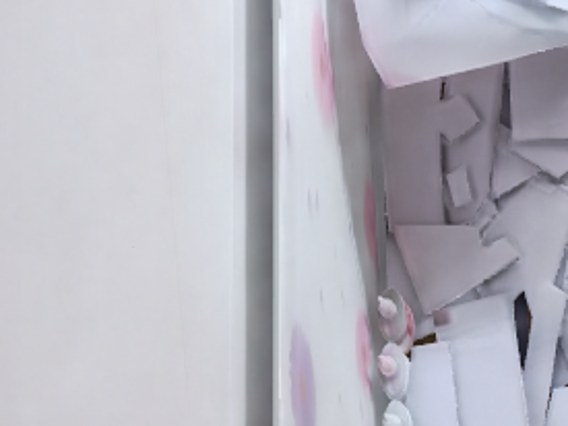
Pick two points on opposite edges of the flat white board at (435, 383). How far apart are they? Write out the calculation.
True size ≈ 4.2 cm
Opposite edges: (409, 383), (454, 383)
Size in pixels = 454 − 409 = 45 px
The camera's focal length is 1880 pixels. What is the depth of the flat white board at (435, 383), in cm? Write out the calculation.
Distance from the camera = focal length × true size / size in pixels = 1880 × 4.2 / 45 = 175.5 cm
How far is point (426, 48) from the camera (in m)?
1.643
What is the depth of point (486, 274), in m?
1.768
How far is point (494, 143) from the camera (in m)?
1.814
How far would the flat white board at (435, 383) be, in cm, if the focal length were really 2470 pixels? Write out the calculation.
Distance from the camera = focal length × true size / size in pixels = 2470 × 4.2 / 45 = 230.5 cm
